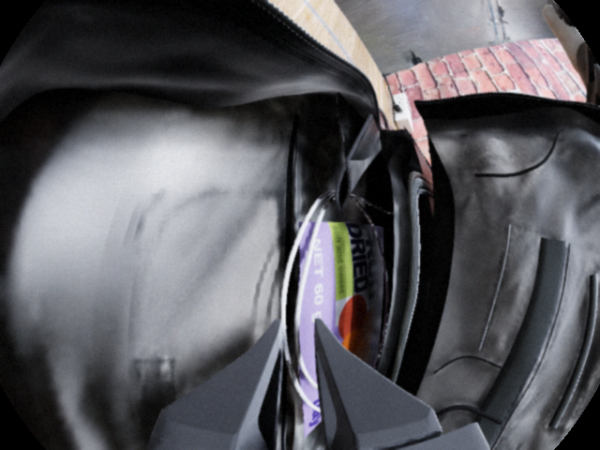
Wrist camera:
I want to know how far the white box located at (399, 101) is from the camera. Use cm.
65.1 centimeters.

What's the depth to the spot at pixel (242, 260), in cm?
12.4 centimeters.

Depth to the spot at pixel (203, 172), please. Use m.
0.108 meters.

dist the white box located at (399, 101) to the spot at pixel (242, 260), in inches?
30.3 inches.

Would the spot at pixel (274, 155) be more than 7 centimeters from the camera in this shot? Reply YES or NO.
YES.

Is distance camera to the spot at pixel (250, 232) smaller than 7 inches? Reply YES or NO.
YES.

